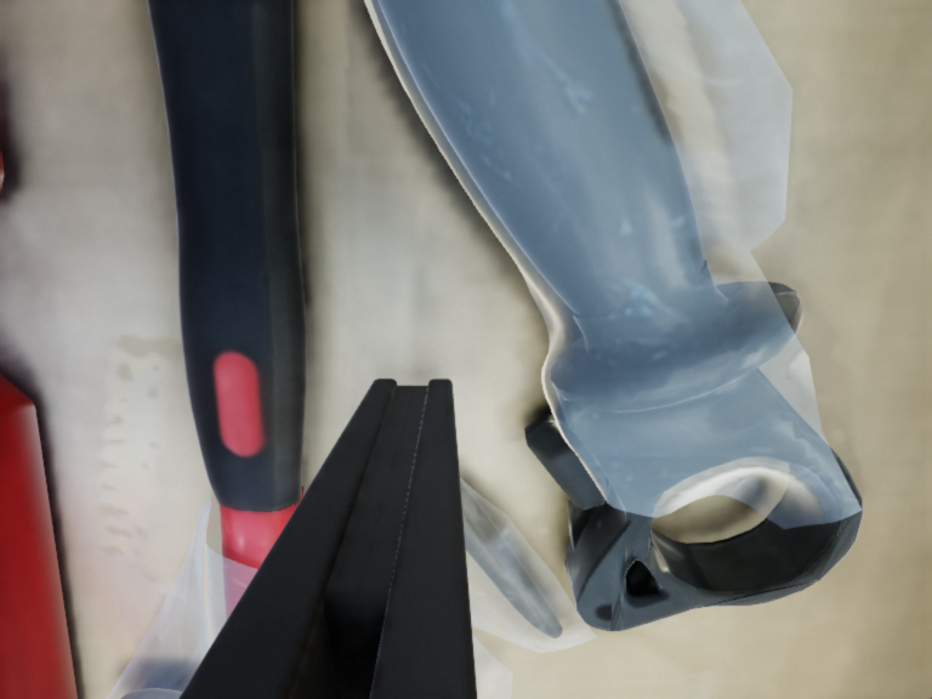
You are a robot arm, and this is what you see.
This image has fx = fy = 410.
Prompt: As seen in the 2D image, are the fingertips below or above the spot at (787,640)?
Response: above

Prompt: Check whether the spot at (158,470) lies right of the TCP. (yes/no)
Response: no

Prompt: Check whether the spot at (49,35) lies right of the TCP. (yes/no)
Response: no

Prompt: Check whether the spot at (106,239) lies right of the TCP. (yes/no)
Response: no

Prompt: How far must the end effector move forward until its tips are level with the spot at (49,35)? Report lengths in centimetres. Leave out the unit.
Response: 2.9

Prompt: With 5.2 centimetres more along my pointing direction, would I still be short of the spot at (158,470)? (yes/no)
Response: no

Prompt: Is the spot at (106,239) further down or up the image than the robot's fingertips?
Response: up

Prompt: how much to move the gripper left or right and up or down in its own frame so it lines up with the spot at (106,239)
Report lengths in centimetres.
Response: left 6.9, up 3.3

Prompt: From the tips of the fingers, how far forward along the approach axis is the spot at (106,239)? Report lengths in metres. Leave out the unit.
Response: 0.026

